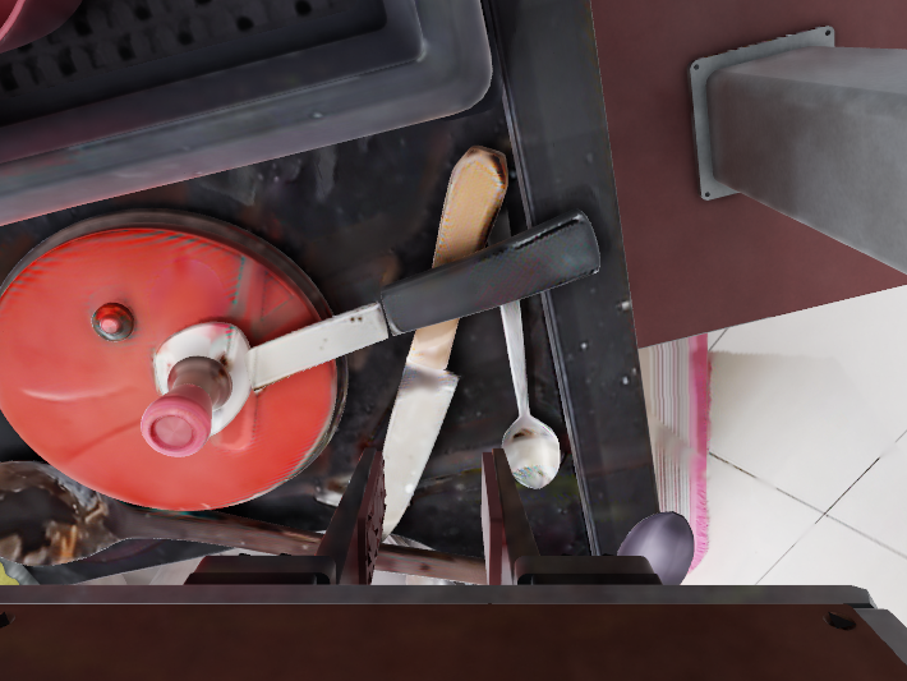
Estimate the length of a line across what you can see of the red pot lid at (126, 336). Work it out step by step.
Actual span ≈ 17.1 cm
Edges: (9, 273), (326, 444)
Span in pixels = √((326 − 9)² + (444 − 273)²) = 360 px
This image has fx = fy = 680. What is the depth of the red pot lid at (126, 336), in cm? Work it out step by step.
Distance from the camera = focal length × actual span / span in pixels = 680 × 17.1 / 360 = 32.3 cm
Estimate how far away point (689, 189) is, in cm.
90.9
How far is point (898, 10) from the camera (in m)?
0.832
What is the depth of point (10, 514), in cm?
38.7
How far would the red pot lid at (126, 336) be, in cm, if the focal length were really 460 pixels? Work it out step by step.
Distance from the camera = focal length × actual span / span in pixels = 460 × 17.1 / 360 = 21.9 cm
